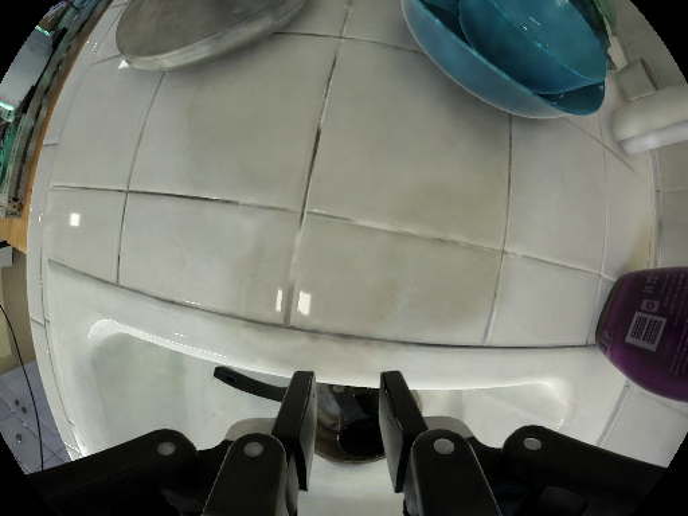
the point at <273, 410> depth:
13.2 inches.
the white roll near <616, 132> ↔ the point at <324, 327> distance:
11.5 inches.
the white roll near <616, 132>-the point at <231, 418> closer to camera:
The white roll near <616, 132>.
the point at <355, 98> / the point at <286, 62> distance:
1.8 inches.
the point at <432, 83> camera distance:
4.9 inches.
